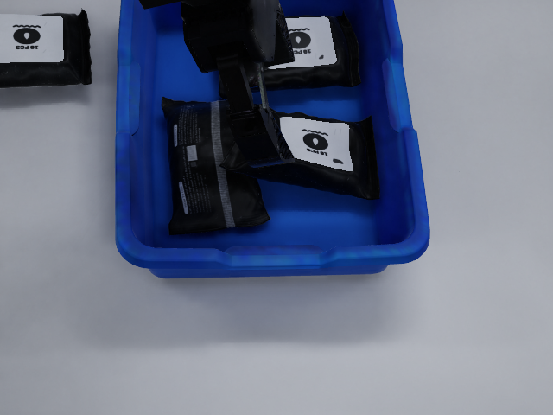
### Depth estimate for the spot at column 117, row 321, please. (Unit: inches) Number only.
30.3

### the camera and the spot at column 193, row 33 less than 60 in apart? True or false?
true

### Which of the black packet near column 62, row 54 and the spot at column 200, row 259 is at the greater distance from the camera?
black packet near column 62, row 54

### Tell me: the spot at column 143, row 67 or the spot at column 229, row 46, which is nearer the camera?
spot at column 229, row 46

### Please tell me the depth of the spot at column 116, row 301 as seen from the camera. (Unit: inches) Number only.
30.7

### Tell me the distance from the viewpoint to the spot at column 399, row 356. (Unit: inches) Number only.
30.3

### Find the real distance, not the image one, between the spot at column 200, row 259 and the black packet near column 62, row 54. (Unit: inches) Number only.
10.4

